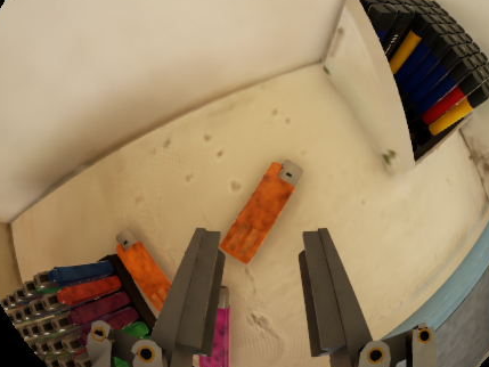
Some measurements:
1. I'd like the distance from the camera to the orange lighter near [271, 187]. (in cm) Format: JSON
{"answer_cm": 13.9}
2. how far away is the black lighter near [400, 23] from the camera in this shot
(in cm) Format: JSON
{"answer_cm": 11.0}
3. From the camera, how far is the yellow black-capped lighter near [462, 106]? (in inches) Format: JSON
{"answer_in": 4.1}
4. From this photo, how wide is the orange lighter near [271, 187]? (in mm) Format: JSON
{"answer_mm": 23}
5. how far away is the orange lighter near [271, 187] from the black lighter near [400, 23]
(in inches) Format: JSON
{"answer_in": 6.2}
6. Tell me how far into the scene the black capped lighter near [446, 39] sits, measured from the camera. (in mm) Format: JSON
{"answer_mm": 95}
